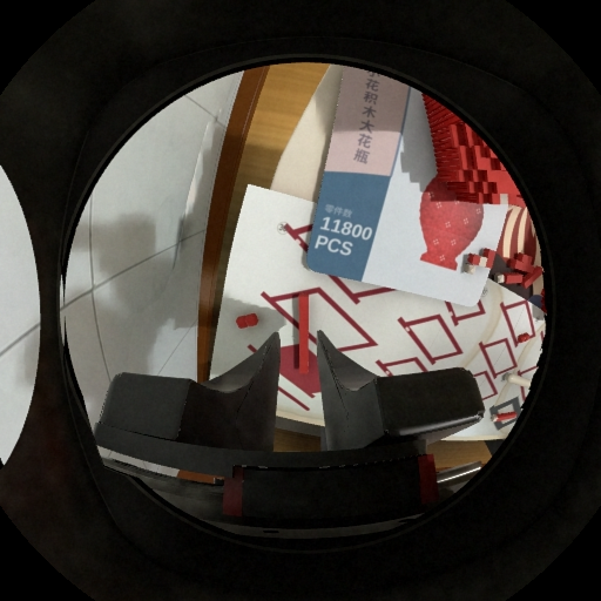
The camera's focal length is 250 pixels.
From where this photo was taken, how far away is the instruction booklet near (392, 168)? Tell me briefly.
13.8 centimeters or so.
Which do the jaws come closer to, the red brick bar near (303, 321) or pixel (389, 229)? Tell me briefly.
the red brick bar near (303, 321)
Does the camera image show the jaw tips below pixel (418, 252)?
Yes.
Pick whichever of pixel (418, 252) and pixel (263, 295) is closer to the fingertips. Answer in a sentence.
It would be pixel (263, 295).
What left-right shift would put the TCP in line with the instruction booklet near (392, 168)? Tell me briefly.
Maybe 6.2 centimeters right.
